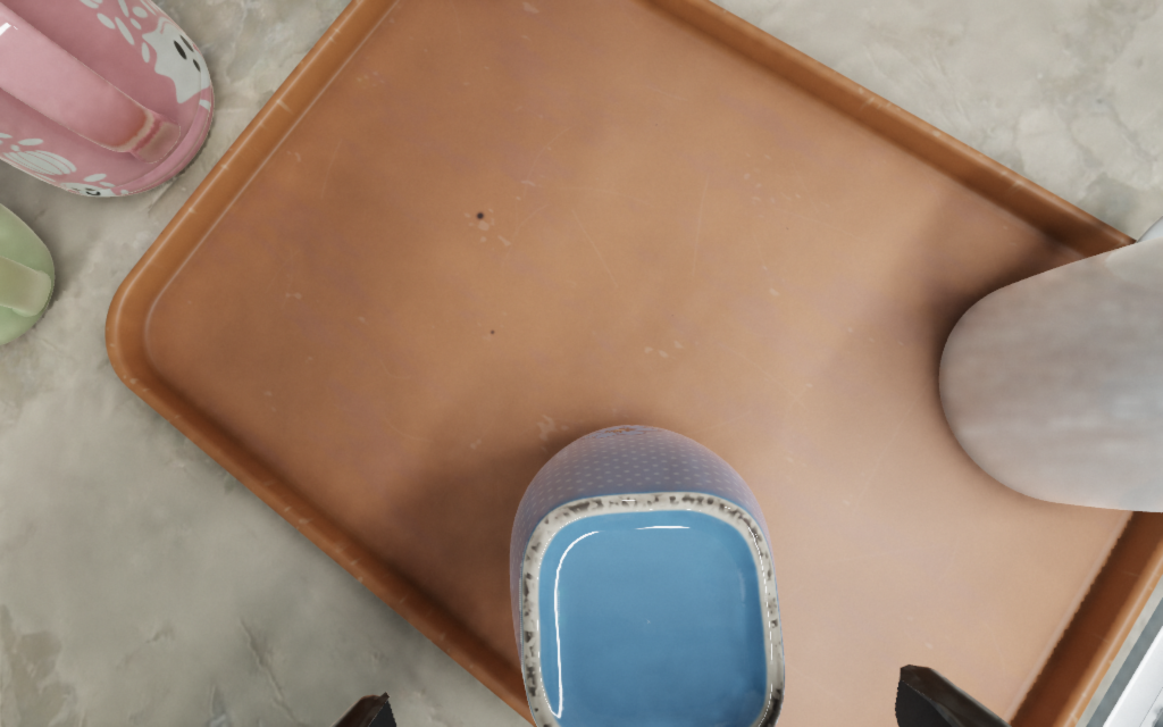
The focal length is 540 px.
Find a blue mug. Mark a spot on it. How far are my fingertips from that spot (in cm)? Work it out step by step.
Where the fingertips would meet: pixel (639, 701), depth ≈ 10.0 cm
Blue mug: pixel (691, 608), depth ≈ 10.6 cm
Ahead = object depth − fingertip depth = 10.6 − 10.0 = 0.6 cm
Right of the fingertips ≈ 1.1 cm
Down from the fingertips ≈ -1.5 cm
Distance = √(ahead² + right² + down²) = √(0.6² + 1.1² + (-1.5)²) = 2.0 cm
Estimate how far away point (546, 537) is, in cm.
10.7
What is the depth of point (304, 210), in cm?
23.7
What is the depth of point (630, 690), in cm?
10.4
